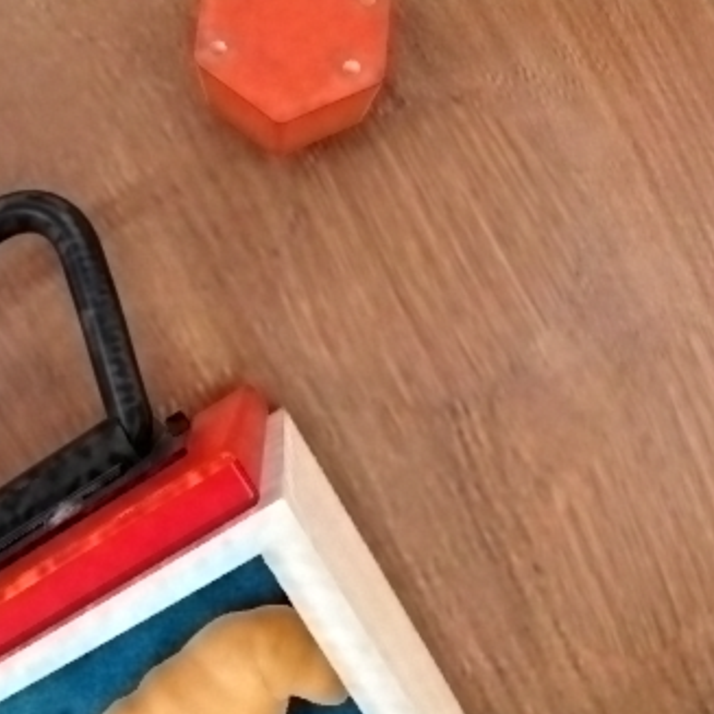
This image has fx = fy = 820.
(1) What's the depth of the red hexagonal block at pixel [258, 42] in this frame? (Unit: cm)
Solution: 15.6 cm.
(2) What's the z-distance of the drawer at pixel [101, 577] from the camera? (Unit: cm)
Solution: 11.3 cm.
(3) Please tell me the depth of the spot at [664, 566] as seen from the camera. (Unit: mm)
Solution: 216 mm.
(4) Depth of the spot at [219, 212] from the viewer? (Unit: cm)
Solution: 19.6 cm.
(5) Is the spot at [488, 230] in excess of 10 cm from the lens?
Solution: Yes.
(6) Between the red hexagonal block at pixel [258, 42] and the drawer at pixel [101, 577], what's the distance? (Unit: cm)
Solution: 10.7 cm.
